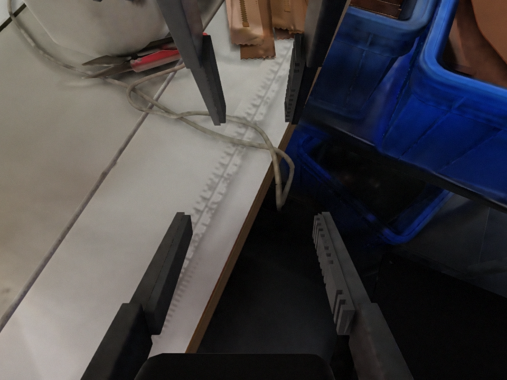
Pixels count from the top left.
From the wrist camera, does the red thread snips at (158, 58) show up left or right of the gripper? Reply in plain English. It's left for the red thread snips at (158, 58).
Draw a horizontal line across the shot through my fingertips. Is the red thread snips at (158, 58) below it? No.
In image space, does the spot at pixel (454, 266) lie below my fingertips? Yes.
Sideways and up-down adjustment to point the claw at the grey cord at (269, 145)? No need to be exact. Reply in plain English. The move is 1cm to the right and 1cm up.
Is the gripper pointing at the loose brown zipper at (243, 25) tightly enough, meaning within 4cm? no
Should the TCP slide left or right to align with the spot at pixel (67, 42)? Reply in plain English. Looks like left.
